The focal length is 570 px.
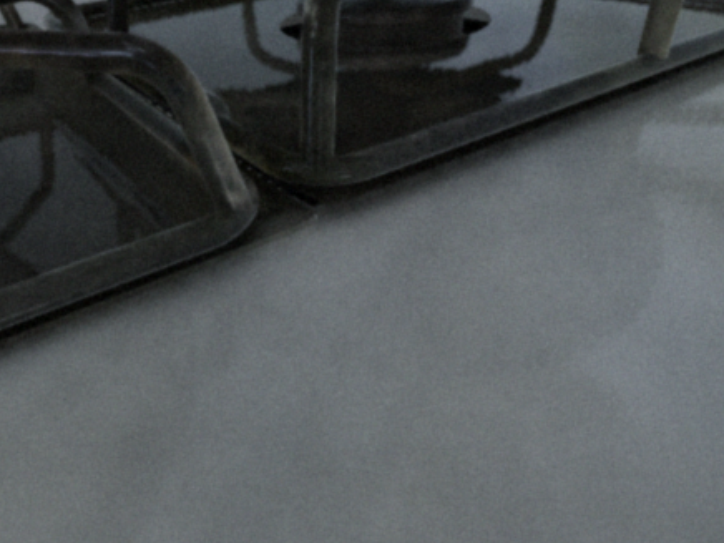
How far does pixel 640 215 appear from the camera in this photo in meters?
0.119

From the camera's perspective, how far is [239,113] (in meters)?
0.150

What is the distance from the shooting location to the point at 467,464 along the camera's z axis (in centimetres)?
7.2

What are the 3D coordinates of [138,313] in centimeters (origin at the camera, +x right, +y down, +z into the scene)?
(-3.7, 0.7, 8.9)

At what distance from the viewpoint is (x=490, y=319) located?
0.305ft

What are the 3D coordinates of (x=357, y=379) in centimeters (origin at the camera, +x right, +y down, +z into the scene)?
(-0.2, 1.5, 8.1)

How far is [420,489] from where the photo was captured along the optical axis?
0.069 meters

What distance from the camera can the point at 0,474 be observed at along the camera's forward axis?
0.064 metres

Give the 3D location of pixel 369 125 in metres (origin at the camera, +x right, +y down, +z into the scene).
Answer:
(0.000, -0.036, 0.144)

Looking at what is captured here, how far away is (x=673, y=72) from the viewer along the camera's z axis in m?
0.174

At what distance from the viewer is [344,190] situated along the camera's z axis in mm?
115

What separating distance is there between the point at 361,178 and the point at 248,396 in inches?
2.10

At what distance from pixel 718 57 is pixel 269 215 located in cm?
14.3

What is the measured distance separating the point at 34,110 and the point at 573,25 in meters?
0.206

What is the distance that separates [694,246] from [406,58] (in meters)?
0.110

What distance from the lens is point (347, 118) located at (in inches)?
5.82
